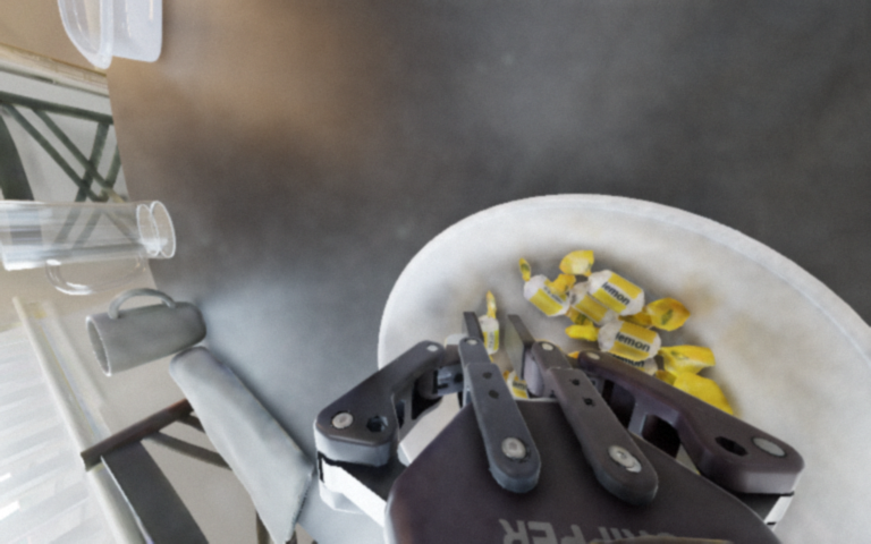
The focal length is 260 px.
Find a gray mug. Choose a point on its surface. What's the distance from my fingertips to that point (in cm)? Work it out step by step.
Where the fingertips would meet: pixel (490, 327), depth ≈ 16.4 cm
Gray mug: pixel (150, 341), depth ≈ 37.2 cm
Ahead = object depth − fingertip depth = 37.2 − 16.4 = 20.8 cm
Right of the fingertips ≈ -44.3 cm
Down from the fingertips ≈ 6.5 cm
Total distance = √(ahead² + right² + down²) = √(20.8² + (-44.3)² + 6.5²) = 49.4 cm
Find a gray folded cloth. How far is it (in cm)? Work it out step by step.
Pixel: (262, 474)
Opposite edges: (196, 346), (300, 514)
Span in pixels = √((300 − 196)² + (514 − 346)²) = 198 px
Physical span ≈ 30.5 cm
Depth = focal length × physical span / span in pixels = 260 × 30.5 / 198 = 40.1 cm
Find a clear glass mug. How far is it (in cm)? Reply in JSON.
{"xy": [26, 244], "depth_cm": 31.9}
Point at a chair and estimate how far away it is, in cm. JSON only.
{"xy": [123, 456], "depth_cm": 48.1}
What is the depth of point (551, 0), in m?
0.134
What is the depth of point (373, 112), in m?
0.199
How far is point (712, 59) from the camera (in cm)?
11.1
